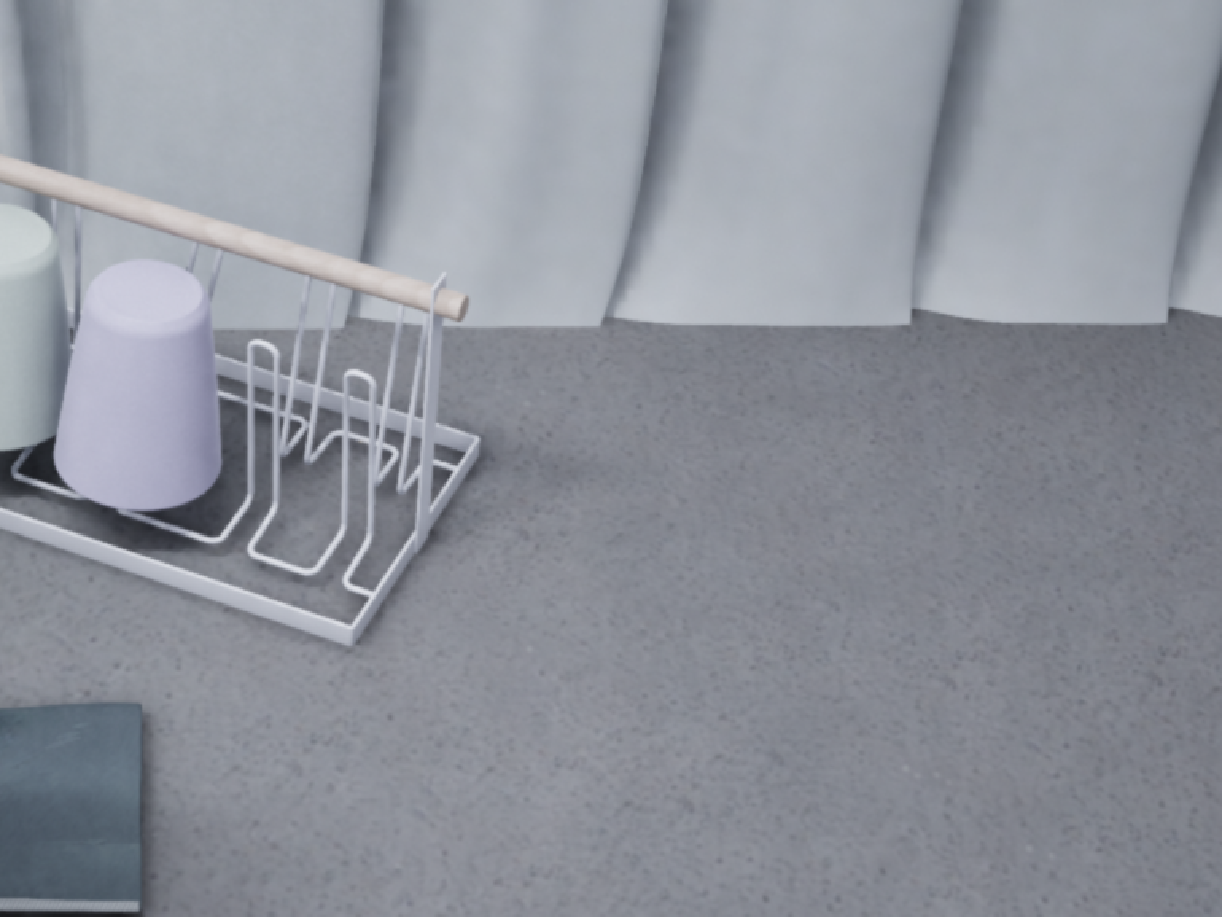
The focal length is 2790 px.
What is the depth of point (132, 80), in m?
1.488
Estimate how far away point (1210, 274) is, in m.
1.635
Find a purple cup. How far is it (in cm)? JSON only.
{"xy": [156, 424], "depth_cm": 135.9}
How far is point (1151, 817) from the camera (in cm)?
132.6
